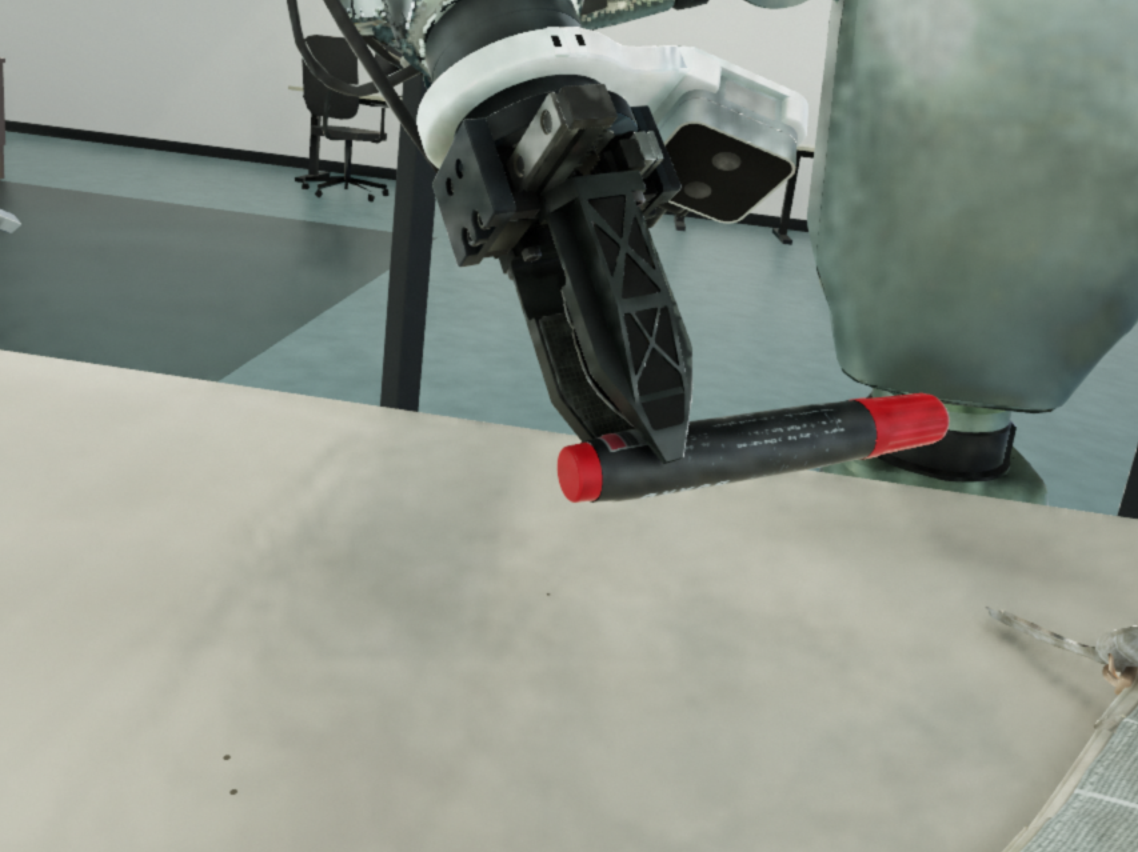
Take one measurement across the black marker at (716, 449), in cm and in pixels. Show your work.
Actual size: about 1.8 cm
Endpoints: (712, 418), (721, 485)
Size in the image = sqrt((721 - 712)^2 + (485 - 418)^2) = 68 px
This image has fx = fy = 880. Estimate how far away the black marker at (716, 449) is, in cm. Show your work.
Depth = focal length * actual size / size in the image = 880 * 1.8 / 68 = 23.3 cm
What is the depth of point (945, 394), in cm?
51.6
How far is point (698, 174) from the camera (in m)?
0.284
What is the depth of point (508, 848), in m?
0.197
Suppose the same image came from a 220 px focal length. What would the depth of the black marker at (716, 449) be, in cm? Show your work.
Depth = focal length * actual size / size in the image = 220 * 1.8 / 68 = 5.8 cm
